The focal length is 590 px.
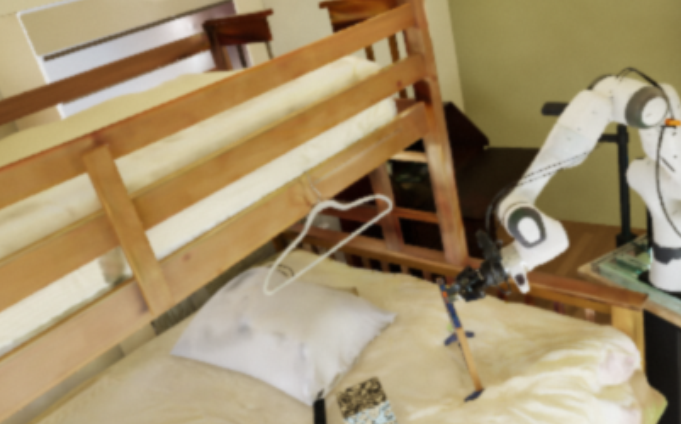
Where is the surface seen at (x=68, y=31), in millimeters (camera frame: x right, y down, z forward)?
(-947, -630, 2053)

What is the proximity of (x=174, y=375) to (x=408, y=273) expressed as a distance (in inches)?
36.45

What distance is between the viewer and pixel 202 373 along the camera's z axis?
6.621 ft

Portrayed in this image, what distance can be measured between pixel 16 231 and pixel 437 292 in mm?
1418

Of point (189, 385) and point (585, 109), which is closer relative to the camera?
point (585, 109)

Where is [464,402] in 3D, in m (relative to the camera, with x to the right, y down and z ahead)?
(0.343, 0.529, 1.638)

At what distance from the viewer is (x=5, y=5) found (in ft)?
6.22

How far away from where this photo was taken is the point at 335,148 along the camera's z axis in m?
1.56

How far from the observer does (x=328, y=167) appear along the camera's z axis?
1543 millimetres

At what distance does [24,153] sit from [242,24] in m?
0.98

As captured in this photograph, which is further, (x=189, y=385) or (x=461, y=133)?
(x=461, y=133)

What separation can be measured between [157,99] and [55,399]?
120.9cm

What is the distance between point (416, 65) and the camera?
174.4cm

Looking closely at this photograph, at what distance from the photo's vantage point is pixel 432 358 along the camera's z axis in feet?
5.97

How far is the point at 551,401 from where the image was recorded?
152.5cm

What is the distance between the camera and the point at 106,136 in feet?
3.57

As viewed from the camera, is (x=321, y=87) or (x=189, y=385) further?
(x=189, y=385)
